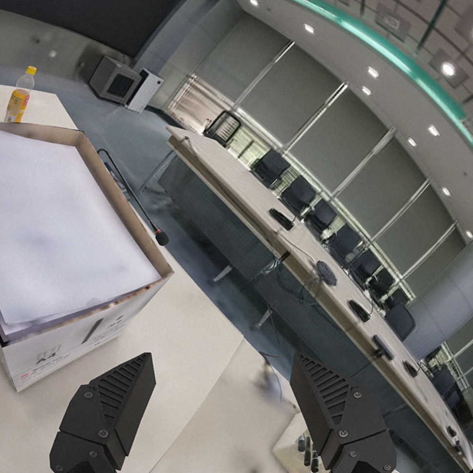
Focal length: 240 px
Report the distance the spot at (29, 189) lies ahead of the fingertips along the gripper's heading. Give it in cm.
8.2 cm
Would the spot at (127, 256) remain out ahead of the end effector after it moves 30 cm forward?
No
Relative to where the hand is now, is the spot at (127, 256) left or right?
Left
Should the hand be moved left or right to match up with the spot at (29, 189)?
Left
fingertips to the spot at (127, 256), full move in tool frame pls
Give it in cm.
Left by 12.3 cm, up by 4.1 cm, forward by 14.6 cm
